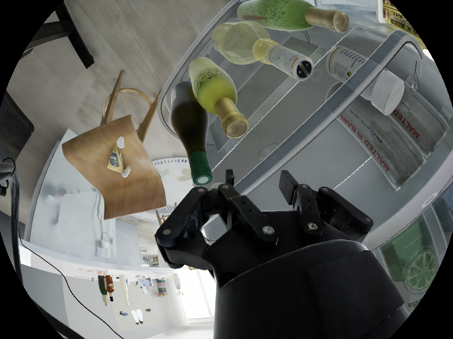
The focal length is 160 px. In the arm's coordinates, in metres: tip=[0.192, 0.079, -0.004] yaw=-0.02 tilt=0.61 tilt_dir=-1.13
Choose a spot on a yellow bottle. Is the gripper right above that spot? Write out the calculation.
Yellow bottle: pixel (217, 93)
Spot straight below the gripper: (241, 148)
Offset right in the image: about -0.011 m
Offset up in the image: about 0.044 m
Image right, in the arm's axes = (cos(yaw), sin(yaw)) = (cos(-0.02), sin(-0.02)) = (1.000, -0.020)
Image up, in the arm's axes = (-sin(yaw), cos(yaw)) = (0.020, 1.000)
Move = offset right * image right + offset up * image up = -0.011 * (1.000, -0.020) + 0.044 * (0.020, 1.000) = (-0.010, 0.044) m
New position = tip + move = (0.192, 0.079) + (-0.010, 0.044) = (0.182, 0.123) m
Length of the move = sqrt((-0.010)^2 + 0.044^2) = 0.045 m
Lined up (within 0.02 m)? 0.045 >= 0.02, so no
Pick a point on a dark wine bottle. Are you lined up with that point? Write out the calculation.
Dark wine bottle: pixel (188, 121)
Spot straight below the gripper: (241, 148)
Offset right in the image: about -0.056 m
Offset up in the image: about -0.009 m, ignoring height (the point only appears above the landing spot because of the viewpoint)
Image right, in the arm's axes = (cos(yaw), sin(yaw)) = (cos(-0.02), sin(-0.02)) = (1.000, -0.020)
Image up, in the arm's axes = (-sin(yaw), cos(yaw)) = (0.020, 1.000)
Move = offset right * image right + offset up * image up = -0.056 * (1.000, -0.020) + (-0.009) * (0.020, 1.000) = (-0.056, -0.008) m
New position = tip + move = (0.192, 0.079) + (-0.056, -0.008) = (0.136, 0.071) m
Length of the move = sqrt((-0.056)^2 + (-0.008)^2) = 0.057 m
Lined up (within 0.02 m)? 0.057 >= 0.02, so no
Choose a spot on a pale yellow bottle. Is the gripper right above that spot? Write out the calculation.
Pale yellow bottle: pixel (238, 46)
Spot straight below the gripper: (241, 148)
Offset right in the image: about 0.031 m
Offset up in the image: about 0.102 m
Image right, in the arm's axes = (cos(yaw), sin(yaw)) = (cos(-0.02), sin(-0.02)) = (1.000, -0.020)
Image up, in the arm's axes = (-sin(yaw), cos(yaw)) = (0.020, 1.000)
Move = offset right * image right + offset up * image up = 0.031 * (1.000, -0.020) + 0.102 * (0.020, 1.000) = (0.033, 0.101) m
New position = tip + move = (0.192, 0.079) + (0.033, 0.101) = (0.225, 0.180) m
Length of the move = sqrt(0.033^2 + 0.101^2) = 0.106 m
Lined up (within 0.02 m)? 0.106 >= 0.02, so no
